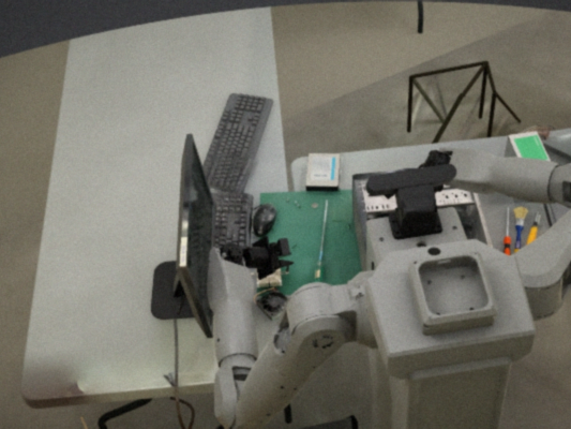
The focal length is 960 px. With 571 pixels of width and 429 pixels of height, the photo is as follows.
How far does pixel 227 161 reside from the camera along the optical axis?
9.964 ft

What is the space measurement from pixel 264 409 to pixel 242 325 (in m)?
0.300

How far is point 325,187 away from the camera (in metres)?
2.935

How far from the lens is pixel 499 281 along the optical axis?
5.534 ft

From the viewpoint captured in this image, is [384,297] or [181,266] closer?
[384,297]

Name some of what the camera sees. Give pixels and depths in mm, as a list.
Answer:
- keyboard (227,166): 3016 mm
- black monitor (203,218): 2613 mm
- blue paint brush (522,210): 2823 mm
- hard drive (318,174): 2967 mm
- black computer mouse (264,221): 2838 mm
- small black fan (272,310): 2630 mm

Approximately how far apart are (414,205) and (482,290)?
0.796 feet

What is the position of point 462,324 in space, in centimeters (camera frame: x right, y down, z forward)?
(29.9, 18.6, 161.8)

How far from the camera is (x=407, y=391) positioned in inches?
67.30

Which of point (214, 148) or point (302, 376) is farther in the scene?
point (214, 148)

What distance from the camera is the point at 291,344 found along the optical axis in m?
1.881

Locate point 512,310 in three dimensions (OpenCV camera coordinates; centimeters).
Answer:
(39.4, 16.6, 165.5)

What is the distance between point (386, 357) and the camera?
1641 millimetres

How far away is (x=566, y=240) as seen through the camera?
76.92 inches

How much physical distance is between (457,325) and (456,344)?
3.5cm

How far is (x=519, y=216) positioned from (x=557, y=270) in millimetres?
949

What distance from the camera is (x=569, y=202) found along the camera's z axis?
2259mm
